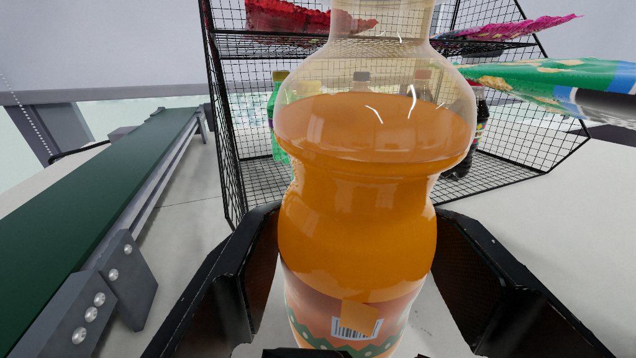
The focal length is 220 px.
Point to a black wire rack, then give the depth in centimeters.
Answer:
[216, 60], 22.6 centimeters

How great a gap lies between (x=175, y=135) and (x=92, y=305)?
301mm

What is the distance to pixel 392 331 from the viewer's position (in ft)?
0.266

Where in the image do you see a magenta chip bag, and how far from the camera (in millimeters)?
[522, 27], 295 millimeters

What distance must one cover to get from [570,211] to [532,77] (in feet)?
0.916

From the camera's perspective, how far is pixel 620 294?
185 mm

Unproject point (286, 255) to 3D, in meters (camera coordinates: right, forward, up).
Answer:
(-0.011, 0.074, -0.026)

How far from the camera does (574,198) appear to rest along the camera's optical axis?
31.2 centimetres

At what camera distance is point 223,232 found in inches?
10.18

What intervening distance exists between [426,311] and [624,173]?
49.6 cm

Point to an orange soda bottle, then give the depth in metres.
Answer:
(379, 241), 0.059 metres

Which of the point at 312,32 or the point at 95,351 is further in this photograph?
the point at 312,32

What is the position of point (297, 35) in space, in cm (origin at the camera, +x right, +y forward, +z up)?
(-2.1, 22.1, 14.5)

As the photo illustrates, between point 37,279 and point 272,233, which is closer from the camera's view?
point 272,233

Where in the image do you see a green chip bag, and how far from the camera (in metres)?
(569,87), 0.113 metres

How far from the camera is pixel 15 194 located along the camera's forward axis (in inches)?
13.38

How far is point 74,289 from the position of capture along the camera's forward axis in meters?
0.116

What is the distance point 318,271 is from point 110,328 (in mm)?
206

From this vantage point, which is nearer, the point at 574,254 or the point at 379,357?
the point at 379,357

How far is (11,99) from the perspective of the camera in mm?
560

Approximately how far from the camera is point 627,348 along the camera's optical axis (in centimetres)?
15.0
